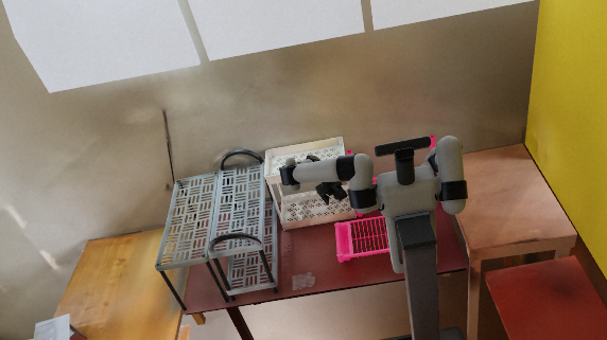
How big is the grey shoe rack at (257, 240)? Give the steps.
Real size: about 68.2 cm
Edges: (241, 149), (243, 293)
Size in the image = sqrt((243 - 241)^2 + (293 - 149)^2) = 144 px
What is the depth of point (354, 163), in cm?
160.6
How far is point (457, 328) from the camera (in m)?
2.543
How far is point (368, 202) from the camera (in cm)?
163.5
